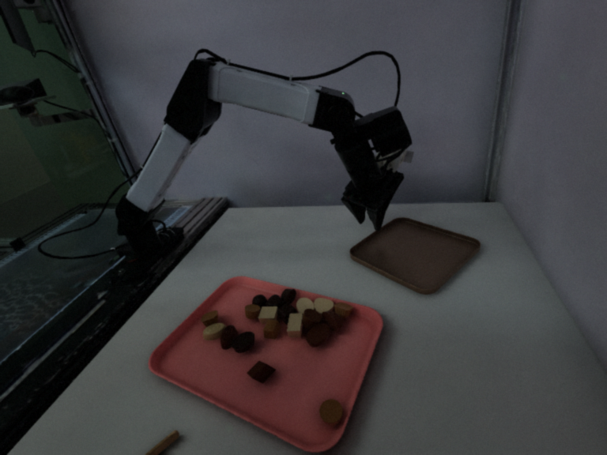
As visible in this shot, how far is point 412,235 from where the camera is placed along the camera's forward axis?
0.68 metres

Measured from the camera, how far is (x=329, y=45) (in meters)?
0.74

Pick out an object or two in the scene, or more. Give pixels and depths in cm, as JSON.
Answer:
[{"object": "brown rectangular chocolate", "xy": [262, 370], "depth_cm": 42.4}, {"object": "white oval chocolate", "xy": [214, 331], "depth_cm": 50.7}, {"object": "brown tray", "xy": [390, 248], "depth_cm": 65.1}, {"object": "brown oval chocolate", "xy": [233, 332], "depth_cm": 49.5}, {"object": "white rectangular chocolate", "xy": [293, 319], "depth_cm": 50.0}, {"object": "round brown chocolate", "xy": [335, 411], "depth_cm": 36.5}]

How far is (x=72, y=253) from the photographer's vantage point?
83.3 cm

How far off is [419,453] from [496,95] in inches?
27.29

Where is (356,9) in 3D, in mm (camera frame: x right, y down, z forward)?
(113, -470, 689)

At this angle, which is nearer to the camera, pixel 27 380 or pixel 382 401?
pixel 382 401

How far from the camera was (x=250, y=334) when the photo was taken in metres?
0.48

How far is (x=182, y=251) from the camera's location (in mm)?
801

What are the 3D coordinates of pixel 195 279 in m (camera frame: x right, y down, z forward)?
(-0.223, 0.107, 0.661)

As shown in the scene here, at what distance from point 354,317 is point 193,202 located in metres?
0.71

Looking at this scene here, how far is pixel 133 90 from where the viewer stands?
0.91m

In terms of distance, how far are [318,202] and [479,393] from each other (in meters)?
0.66

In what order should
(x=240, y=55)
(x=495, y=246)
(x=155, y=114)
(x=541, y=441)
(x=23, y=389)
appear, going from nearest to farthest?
(x=541, y=441) < (x=23, y=389) < (x=495, y=246) < (x=240, y=55) < (x=155, y=114)

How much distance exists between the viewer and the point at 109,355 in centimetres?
51.8

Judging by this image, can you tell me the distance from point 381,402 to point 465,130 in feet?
2.13

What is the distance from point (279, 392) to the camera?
0.41 m

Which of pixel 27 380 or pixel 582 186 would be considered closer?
pixel 582 186
